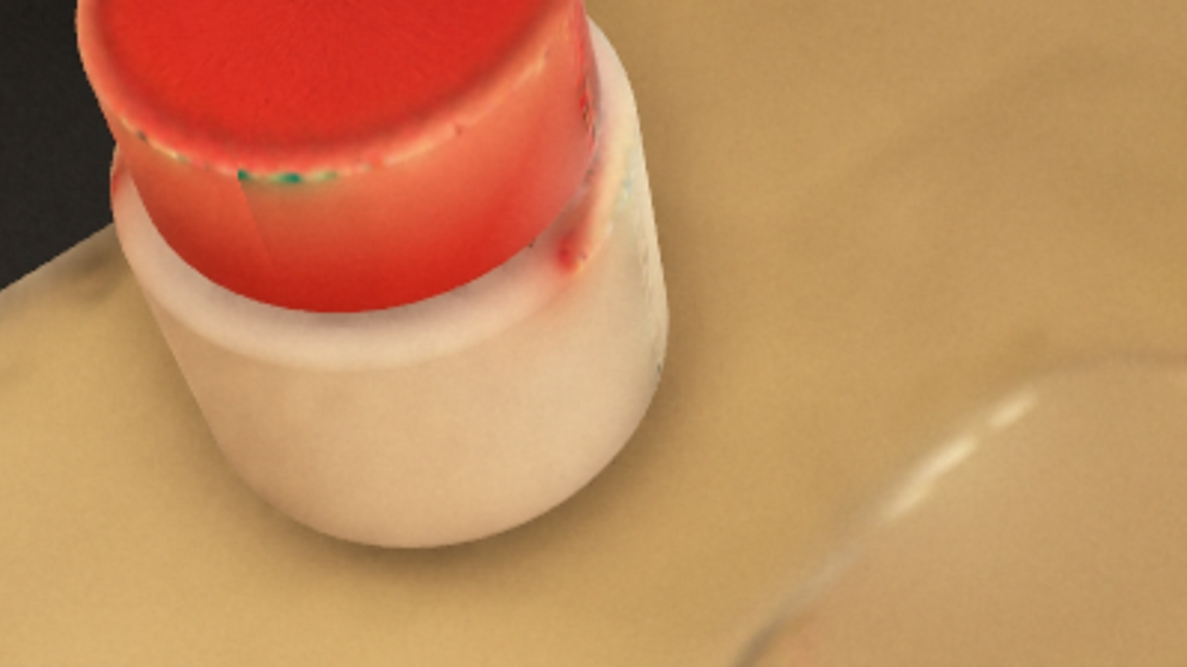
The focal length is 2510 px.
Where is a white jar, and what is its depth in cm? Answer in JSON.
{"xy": [370, 400], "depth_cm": 20.4}
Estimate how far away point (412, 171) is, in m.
0.187
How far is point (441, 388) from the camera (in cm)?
20.5
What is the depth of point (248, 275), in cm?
19.7
